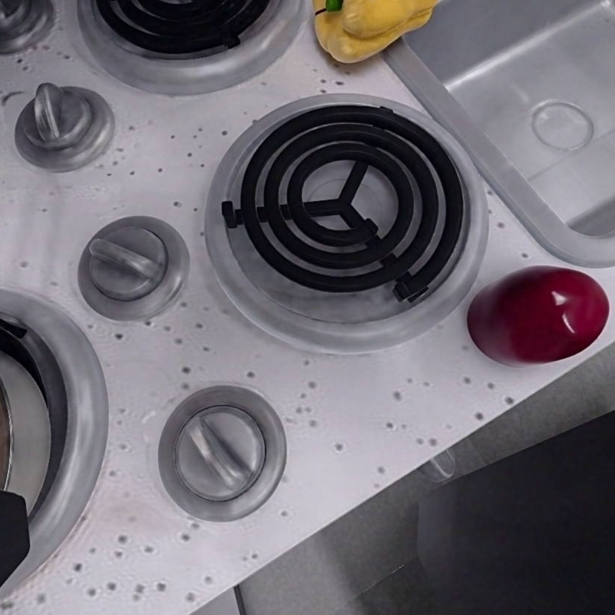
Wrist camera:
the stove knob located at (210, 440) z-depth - 142 millimetres
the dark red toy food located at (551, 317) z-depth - 137 millimetres
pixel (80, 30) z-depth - 211 millimetres
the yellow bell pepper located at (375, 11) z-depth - 171 millimetres
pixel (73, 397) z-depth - 154 millimetres
